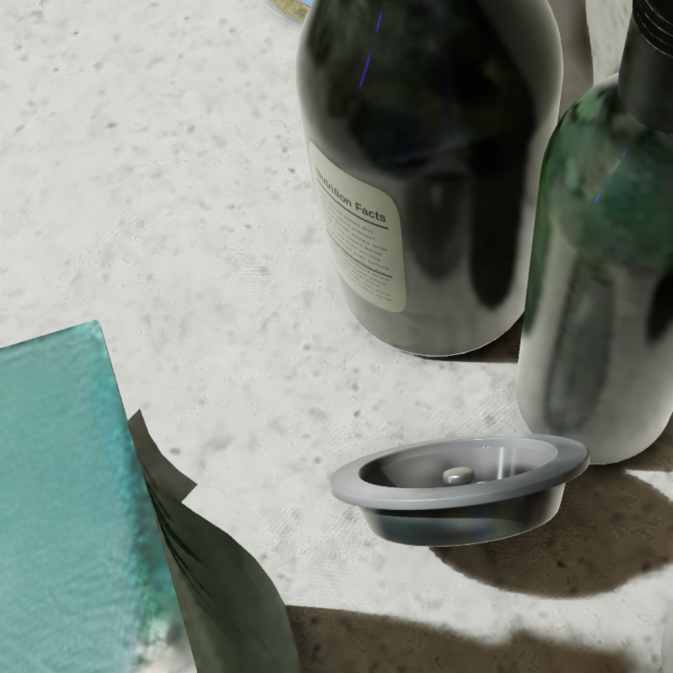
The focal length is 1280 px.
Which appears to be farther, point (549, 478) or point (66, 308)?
point (66, 308)

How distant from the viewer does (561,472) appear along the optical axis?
45.0 cm

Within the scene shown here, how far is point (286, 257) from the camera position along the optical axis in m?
0.584

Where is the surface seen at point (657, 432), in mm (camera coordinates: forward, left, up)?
(517, -130, -39)

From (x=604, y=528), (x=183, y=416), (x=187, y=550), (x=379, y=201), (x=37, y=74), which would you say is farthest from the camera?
(x=37, y=74)

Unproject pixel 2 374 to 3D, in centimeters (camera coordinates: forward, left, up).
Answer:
(25.5, 6.7, -0.8)

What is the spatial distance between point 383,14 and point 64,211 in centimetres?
26.8

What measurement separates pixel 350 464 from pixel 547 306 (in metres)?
0.120

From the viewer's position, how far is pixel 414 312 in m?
0.509

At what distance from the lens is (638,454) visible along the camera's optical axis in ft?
1.750

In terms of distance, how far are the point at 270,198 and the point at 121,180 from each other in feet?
0.238

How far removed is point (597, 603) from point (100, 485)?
317mm

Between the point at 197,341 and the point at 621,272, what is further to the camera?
the point at 197,341

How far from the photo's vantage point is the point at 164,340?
22.54 inches

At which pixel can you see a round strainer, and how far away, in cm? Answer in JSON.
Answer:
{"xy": [434, 503], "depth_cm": 43.9}

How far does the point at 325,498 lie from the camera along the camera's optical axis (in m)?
0.537

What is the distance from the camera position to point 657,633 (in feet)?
1.654

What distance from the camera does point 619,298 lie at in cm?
38.5
